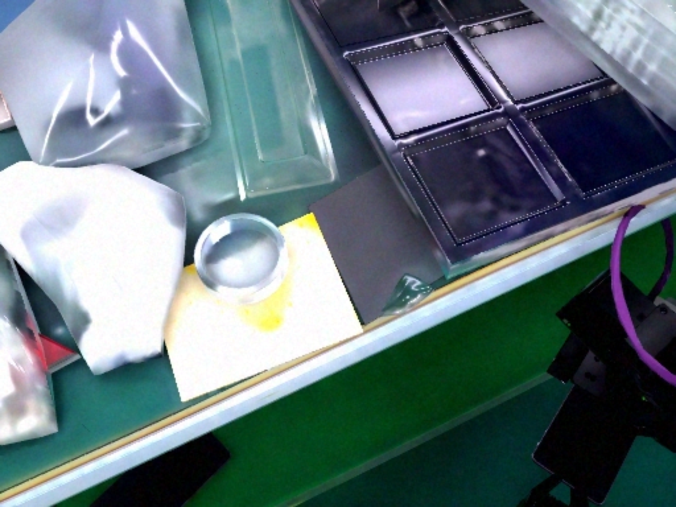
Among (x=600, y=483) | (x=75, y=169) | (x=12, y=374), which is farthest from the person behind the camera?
(x=600, y=483)

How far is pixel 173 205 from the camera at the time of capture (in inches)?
20.06

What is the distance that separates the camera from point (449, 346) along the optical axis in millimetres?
982

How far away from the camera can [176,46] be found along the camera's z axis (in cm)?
57.6

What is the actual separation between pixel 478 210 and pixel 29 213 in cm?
31.9

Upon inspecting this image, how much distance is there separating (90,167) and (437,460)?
0.591 m

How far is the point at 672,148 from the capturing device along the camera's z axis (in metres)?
0.554

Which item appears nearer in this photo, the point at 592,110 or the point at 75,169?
the point at 75,169

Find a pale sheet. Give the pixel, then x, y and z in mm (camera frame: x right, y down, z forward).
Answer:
(242,343), at (-67, 63, 491)

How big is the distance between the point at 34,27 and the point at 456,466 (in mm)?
691

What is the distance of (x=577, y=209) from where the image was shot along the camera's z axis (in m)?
0.523

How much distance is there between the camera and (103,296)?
46.4 centimetres

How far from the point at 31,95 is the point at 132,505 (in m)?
0.550

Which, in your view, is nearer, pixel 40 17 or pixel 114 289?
pixel 114 289

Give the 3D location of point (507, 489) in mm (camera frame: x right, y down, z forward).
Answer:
(215, 298, 892)

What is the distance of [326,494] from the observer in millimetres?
889

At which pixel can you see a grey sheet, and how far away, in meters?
(358, 217), 0.537 meters

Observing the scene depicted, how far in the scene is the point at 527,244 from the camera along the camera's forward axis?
52.5cm

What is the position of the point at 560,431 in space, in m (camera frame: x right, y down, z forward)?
(0.247, 0.197, 0.784)
